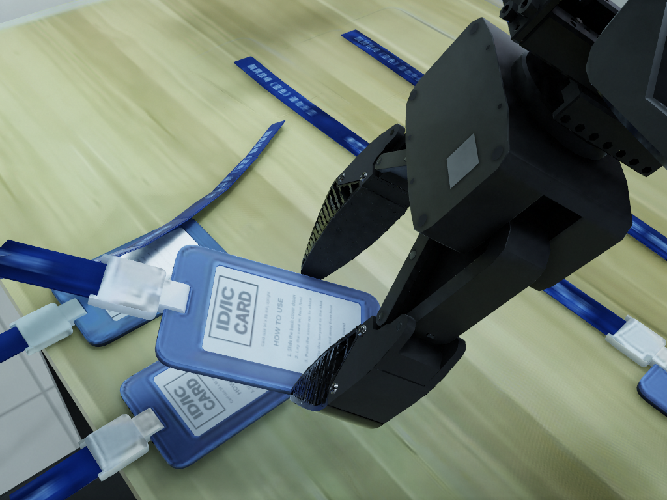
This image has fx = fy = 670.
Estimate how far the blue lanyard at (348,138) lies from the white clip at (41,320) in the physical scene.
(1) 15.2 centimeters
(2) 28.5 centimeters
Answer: 2
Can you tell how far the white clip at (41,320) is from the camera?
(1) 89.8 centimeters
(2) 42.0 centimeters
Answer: 2
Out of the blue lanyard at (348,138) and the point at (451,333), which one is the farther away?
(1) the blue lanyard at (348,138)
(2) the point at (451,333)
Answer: 1
